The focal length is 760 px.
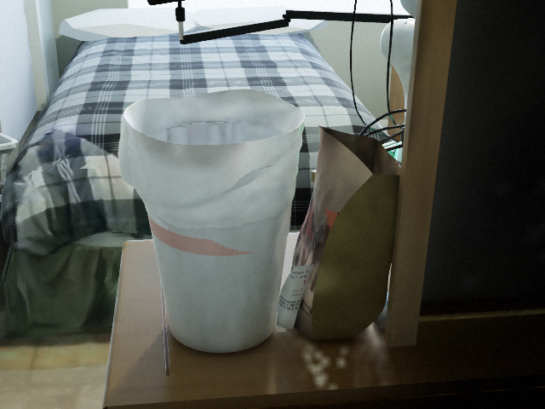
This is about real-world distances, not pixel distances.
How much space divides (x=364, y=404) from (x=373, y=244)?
21.7 cm

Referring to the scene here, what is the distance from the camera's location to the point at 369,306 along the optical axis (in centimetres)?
108.6

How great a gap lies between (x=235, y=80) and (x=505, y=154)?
2.17 metres

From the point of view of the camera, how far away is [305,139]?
2.56m

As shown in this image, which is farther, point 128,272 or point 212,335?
point 128,272

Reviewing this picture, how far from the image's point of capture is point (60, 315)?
8.927 ft

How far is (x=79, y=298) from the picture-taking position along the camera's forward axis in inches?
104.89

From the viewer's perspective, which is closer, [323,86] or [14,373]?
[14,373]

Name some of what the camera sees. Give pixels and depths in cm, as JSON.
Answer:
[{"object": "bin", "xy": [218, 169], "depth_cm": 92.8}, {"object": "brown paper bag", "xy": [348, 235], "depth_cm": 102.2}]

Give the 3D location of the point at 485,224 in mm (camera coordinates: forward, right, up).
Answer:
(1024, 288, -27)

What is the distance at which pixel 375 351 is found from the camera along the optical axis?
108.2 cm

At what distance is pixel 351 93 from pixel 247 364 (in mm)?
2190

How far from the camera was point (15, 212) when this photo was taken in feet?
8.02

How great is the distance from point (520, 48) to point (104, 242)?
1.83 m

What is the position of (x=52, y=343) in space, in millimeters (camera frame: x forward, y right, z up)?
(2654, -769, -487)

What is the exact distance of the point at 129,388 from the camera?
100.2cm

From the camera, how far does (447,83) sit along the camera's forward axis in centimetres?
91.8

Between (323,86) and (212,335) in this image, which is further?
(323,86)
